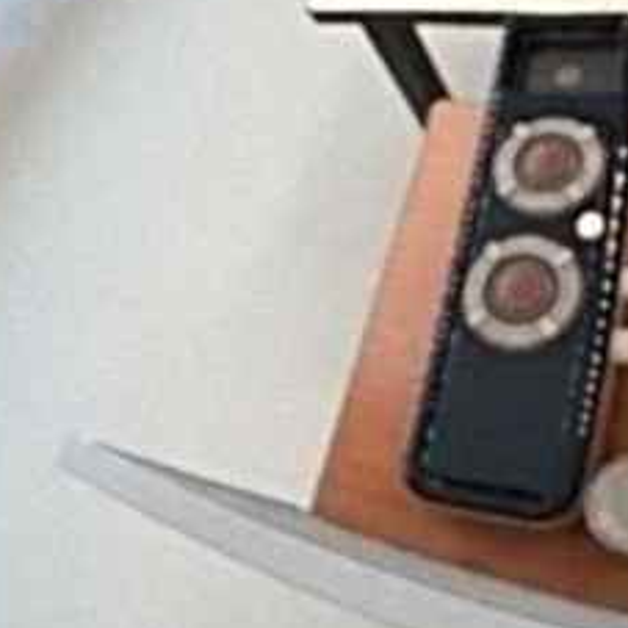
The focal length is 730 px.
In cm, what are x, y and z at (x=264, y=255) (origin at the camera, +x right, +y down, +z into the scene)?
(-11.7, -13.5, 169.2)

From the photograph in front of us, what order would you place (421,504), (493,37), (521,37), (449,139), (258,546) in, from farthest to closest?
1. (493,37)
2. (449,139)
3. (521,37)
4. (421,504)
5. (258,546)

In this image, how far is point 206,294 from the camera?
1732mm

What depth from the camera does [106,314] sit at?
1.87 meters

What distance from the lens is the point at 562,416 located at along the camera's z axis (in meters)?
0.48

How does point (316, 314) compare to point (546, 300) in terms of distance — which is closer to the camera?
point (546, 300)

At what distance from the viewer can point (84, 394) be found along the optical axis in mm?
1803

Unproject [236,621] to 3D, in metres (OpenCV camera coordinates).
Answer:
(-0.168, 0.623, 1.384)

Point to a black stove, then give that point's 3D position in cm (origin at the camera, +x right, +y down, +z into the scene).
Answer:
(529, 242), at (16.4, -5.3, 53.1)

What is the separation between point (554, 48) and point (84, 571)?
4.977 feet

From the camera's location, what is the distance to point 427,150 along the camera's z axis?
689 mm

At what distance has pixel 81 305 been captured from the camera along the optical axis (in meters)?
1.93

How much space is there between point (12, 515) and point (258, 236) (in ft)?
3.25

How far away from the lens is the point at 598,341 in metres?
0.48

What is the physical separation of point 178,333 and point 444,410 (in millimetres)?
1277

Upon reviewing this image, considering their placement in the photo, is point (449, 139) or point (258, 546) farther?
point (449, 139)

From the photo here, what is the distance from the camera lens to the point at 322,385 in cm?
149.2

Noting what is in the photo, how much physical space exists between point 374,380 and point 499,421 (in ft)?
0.49
